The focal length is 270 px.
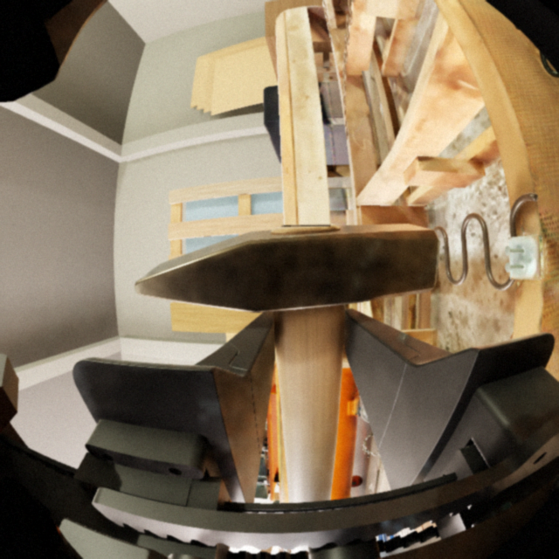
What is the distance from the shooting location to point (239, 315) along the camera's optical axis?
158.3 cm

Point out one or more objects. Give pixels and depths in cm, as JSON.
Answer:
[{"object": "hammer", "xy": [316, 254], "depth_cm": 8.2}]

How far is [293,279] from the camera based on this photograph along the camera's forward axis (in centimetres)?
8.4

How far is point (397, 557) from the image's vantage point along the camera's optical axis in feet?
0.040

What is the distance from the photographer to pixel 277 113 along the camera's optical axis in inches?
61.59

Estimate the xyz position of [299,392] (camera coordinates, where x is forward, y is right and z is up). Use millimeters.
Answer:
(102, 8, -45)

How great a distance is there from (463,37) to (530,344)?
17.7cm

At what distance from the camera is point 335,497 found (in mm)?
1131

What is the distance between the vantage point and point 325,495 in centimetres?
13.2

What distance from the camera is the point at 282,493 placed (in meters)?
1.237

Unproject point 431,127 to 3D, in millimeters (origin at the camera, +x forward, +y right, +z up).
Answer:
(239, 171, 171)

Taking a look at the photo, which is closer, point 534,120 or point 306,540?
point 306,540

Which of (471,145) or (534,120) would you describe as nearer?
(534,120)

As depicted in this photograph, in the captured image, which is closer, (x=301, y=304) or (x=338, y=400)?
(x=301, y=304)

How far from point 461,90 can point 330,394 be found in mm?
264

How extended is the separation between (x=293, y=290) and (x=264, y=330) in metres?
0.016

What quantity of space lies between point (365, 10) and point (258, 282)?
27.16 inches

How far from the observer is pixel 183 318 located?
5.372ft
